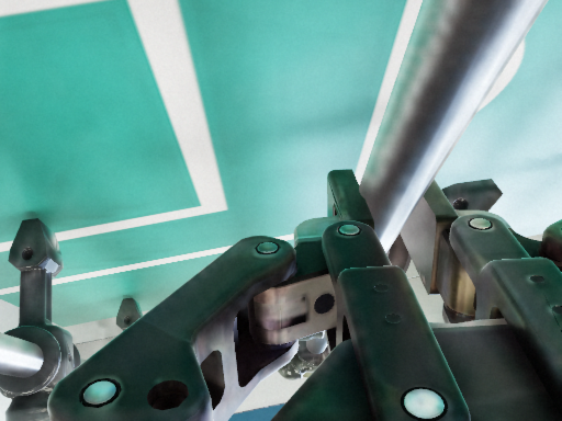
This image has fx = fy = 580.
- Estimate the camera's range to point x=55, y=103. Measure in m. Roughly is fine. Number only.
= 0.22
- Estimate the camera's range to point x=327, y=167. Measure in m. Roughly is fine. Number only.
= 0.32
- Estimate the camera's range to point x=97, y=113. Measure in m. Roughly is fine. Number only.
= 0.23
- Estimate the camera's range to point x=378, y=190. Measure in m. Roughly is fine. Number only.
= 0.14
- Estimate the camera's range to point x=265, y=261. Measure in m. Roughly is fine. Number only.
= 0.12
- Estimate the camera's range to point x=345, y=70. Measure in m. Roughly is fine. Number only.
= 0.23
